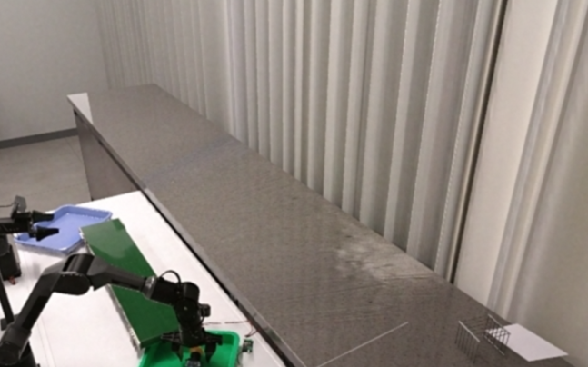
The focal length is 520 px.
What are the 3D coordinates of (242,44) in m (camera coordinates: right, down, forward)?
(-0.244, -0.645, 2.481)

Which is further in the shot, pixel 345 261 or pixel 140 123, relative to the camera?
pixel 140 123

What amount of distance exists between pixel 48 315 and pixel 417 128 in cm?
126.5

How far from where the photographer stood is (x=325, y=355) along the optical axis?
1260 millimetres

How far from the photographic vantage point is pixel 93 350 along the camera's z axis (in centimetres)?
139.4

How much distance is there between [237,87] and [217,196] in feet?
2.381

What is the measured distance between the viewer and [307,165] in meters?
2.195

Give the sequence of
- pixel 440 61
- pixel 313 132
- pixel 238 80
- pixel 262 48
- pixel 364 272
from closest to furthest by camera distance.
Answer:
pixel 440 61
pixel 364 272
pixel 313 132
pixel 262 48
pixel 238 80

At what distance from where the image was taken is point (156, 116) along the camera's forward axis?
3.037 meters

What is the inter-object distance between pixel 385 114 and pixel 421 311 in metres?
0.654

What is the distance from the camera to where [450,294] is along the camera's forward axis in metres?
1.496

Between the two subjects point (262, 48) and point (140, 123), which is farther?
point (140, 123)

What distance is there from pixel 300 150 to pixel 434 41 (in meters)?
0.853

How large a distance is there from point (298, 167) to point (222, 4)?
1.010 metres

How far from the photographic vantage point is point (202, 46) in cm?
283.0

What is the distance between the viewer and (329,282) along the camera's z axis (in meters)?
1.545

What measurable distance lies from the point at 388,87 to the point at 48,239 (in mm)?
1360

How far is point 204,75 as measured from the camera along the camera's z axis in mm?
2896

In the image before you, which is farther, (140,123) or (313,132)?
(140,123)

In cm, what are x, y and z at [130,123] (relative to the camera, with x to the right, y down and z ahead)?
(-91.7, -33.1, 291.5)

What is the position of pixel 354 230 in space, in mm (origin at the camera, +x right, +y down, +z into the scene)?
(212, 165, 1833)

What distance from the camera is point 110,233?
6.088 ft

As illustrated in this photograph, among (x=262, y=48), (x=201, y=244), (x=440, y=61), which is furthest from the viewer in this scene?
(x=262, y=48)
